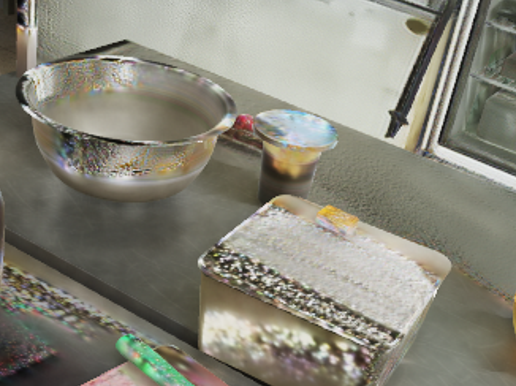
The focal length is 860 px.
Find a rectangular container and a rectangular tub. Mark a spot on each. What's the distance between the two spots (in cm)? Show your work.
Rectangular container: pixel (306, 260), depth ~ 84.2 cm
Rectangular tub: pixel (287, 351), depth ~ 80.1 cm
Gap in the image plane ~ 8.7 cm
Depth gap = 84.2 - 80.1 = 4.1 cm
Distance = sqrt(gap in the image plane**2 + depth gap**2) = sqrt(8.7**2 + 4.1**2) = 9.6 cm
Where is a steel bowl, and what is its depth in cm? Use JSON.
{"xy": [124, 132], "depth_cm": 123.2}
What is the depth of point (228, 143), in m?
1.29
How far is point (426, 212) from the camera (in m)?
1.20
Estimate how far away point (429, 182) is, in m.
1.28
